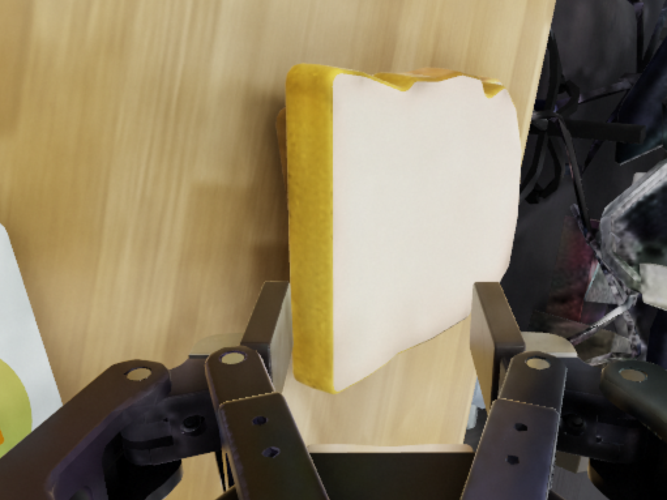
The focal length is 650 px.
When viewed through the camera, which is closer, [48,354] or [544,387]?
[544,387]

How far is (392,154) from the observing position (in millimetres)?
217

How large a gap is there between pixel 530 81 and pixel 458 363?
0.554 ft

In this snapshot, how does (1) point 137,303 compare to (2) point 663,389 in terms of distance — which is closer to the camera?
(2) point 663,389

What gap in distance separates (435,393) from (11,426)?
24.1cm

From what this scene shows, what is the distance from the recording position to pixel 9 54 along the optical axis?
0.16m

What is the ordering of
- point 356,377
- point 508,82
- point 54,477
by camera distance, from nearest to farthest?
point 54,477 → point 356,377 → point 508,82

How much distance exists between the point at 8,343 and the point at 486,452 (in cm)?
11.4

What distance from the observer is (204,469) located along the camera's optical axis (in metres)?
0.24

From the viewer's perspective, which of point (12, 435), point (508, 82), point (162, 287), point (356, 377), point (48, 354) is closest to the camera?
point (12, 435)

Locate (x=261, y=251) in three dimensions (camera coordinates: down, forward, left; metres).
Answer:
(0.000, 0.236, 0.026)

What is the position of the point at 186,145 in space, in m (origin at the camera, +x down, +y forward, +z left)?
(-0.032, 0.203, 0.045)

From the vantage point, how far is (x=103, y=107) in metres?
0.18

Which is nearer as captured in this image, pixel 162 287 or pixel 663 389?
pixel 663 389

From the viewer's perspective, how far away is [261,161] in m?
0.23

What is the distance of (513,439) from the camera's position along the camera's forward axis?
10.5cm

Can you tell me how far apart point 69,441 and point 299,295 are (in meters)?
0.11

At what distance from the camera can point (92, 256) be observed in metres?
0.19

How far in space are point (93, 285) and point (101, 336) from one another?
0.053 ft

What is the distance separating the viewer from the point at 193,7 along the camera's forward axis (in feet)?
0.64

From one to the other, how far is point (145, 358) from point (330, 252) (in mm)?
67

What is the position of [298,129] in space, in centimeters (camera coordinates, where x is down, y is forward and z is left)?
(-3.7, 19.9, 1.1)

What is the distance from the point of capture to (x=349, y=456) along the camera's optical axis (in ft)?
0.36
